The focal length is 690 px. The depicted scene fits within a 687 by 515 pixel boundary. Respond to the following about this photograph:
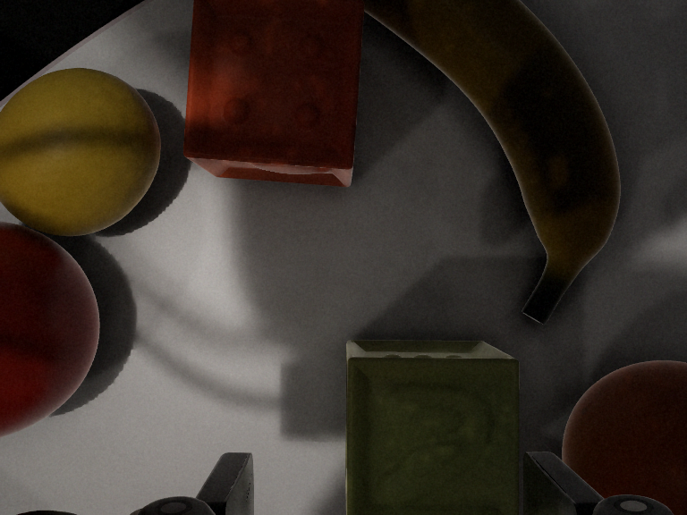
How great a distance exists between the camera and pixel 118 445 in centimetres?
26.9

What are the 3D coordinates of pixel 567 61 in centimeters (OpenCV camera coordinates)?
(7.8, -6.8, 24.1)

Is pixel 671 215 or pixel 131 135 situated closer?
pixel 131 135

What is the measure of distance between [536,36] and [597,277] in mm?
97

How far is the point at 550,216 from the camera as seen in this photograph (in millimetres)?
245

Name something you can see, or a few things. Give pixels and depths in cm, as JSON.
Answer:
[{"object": "yellow fruit", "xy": [84, 149], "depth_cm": 21.7}, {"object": "banana", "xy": [529, 97], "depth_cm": 23.7}]

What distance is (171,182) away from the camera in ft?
0.887

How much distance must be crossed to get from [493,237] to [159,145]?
0.131 metres

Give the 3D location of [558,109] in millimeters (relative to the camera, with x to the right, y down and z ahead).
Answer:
(73, -50, 235)

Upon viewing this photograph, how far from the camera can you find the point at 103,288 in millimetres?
270

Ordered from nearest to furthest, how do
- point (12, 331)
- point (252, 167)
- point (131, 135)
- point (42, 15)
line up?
point (12, 331), point (131, 135), point (252, 167), point (42, 15)

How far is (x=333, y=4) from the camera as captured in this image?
0.713 ft

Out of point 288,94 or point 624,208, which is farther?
point 624,208

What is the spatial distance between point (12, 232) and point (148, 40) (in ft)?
0.310

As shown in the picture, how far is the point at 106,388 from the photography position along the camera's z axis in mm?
270

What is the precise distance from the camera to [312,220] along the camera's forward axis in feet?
0.888

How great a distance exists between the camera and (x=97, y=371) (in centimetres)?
27.0

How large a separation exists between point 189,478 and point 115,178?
0.121 meters
